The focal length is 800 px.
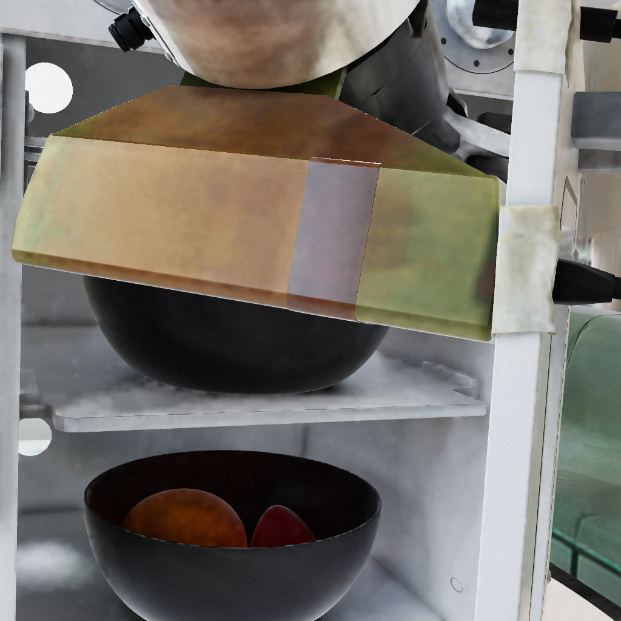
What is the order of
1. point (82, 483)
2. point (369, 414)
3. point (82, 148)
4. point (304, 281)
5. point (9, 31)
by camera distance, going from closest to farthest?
point (304, 281) < point (82, 148) < point (9, 31) < point (369, 414) < point (82, 483)

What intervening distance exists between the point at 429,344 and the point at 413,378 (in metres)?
0.041

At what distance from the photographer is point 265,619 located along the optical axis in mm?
406

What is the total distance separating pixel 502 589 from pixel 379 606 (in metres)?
0.335

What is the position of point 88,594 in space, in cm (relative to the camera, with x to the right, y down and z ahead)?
(-13.1, 16.7, 47.4)

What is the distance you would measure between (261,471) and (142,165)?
14.65 inches

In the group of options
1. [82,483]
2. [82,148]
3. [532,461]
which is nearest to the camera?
[532,461]

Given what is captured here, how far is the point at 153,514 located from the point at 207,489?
0.329 feet

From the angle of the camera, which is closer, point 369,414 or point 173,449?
point 369,414

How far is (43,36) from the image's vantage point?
296 millimetres

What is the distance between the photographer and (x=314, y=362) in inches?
14.57

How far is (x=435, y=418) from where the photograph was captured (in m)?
0.480

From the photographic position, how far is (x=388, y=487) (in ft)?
1.755

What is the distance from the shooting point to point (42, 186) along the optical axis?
0.735 feet

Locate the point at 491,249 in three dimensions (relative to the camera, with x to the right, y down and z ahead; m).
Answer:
(0.040, -0.014, 0.180)

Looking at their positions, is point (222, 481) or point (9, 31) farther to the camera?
point (222, 481)

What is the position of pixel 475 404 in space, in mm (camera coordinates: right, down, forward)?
(81, 46, 393)

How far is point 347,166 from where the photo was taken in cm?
19.2

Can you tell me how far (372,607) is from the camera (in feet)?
1.564

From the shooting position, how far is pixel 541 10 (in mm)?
153

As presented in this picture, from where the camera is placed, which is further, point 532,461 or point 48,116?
point 48,116

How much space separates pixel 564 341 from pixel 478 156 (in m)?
0.102

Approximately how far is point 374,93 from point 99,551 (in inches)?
11.65
